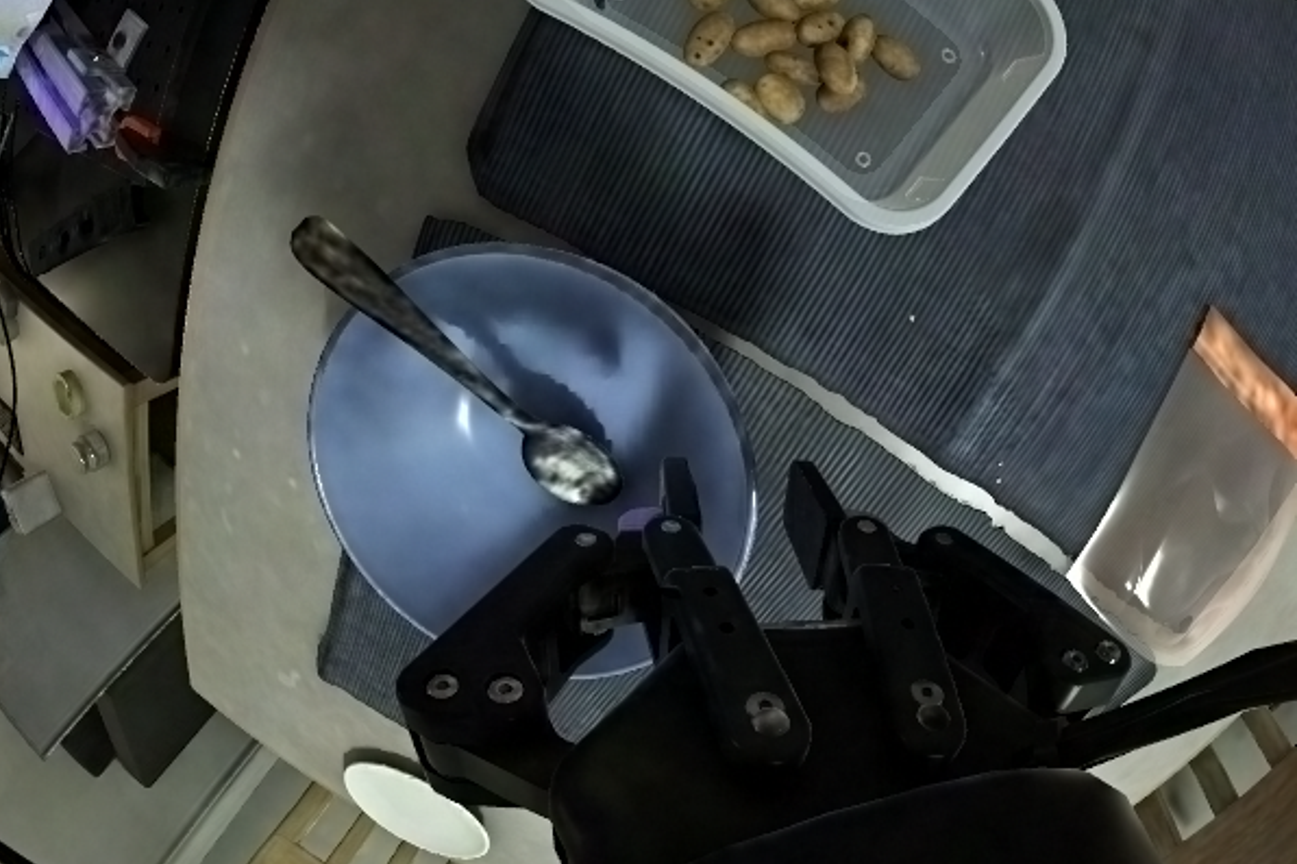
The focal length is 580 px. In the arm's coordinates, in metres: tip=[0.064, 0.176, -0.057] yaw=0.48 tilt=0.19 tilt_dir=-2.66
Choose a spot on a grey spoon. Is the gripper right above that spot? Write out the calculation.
Grey spoon: pixel (564, 447)
Where the gripper would land: (736, 473)
Offset right in the image ≈ -0.065 m
Offset up in the image ≈ -0.009 m, after correcting for the viewing angle (in raw pixels, the point is above the landing spot)
Image right, in the arm's axes = (cos(yaw), sin(yaw)) = (cos(0.48), sin(0.48)) = (0.887, 0.462)
Image up, in the arm's axes = (-sin(yaw), cos(yaw)) = (-0.462, 0.887)
Move = offset right * image right + offset up * image up = -0.065 * (0.887, 0.462) + (-0.009) * (-0.462, 0.887) = (-0.053, -0.038) m
New position = tip + move = (0.064, 0.176) + (-0.053, -0.038) = (0.011, 0.138) m
Length of the move = sqrt((-0.053)^2 + (-0.038)^2) = 0.065 m
Lined up (within 0.02 m)? 0.065 >= 0.02, so no
